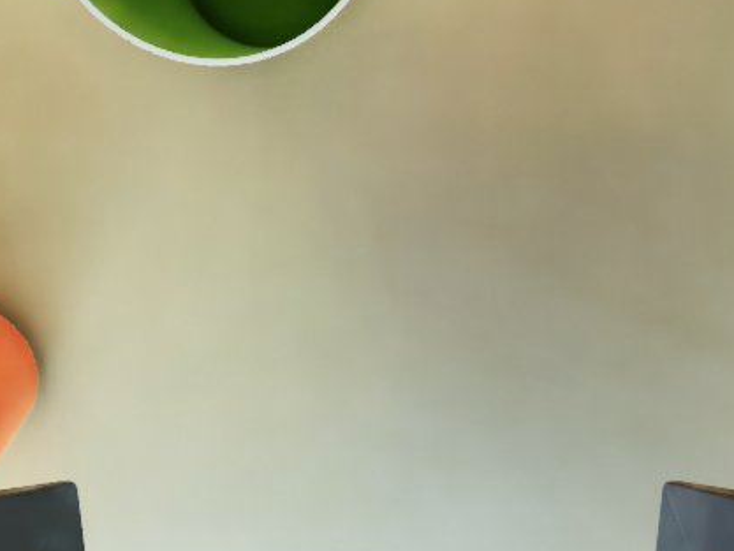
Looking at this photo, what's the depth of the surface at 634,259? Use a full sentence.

From the lens, the surface at 634,259 is about 10.7 inches away.

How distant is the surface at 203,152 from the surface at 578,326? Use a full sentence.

distance from the surface at 578,326 to the surface at 203,152 is roughly 5.7 inches

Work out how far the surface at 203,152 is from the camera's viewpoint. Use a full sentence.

Measured from the camera, the surface at 203,152 is 10.5 inches away.

